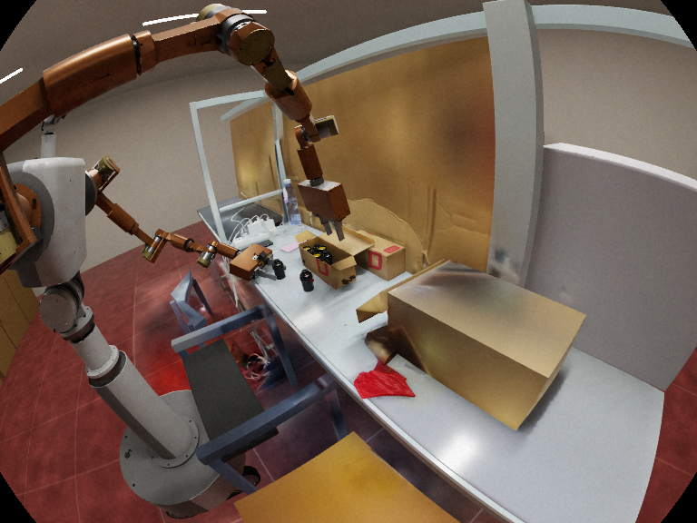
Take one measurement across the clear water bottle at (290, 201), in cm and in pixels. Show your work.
Actual size ≈ 20.8 cm
Opposite edges: (287, 184), (295, 225)
Size in the image = √((295 - 287)² + (225 - 184)²) = 42 px
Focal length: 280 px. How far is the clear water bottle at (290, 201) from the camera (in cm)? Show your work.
Distance from the camera = focal length × actual size / size in the image = 280 × 20.8 / 42 = 138.7 cm
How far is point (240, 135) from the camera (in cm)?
174.6
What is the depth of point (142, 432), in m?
0.608
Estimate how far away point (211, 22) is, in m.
0.247
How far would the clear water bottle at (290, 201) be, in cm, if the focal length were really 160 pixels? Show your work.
Distance from the camera = focal length × actual size / size in the image = 160 × 20.8 / 42 = 79.2 cm
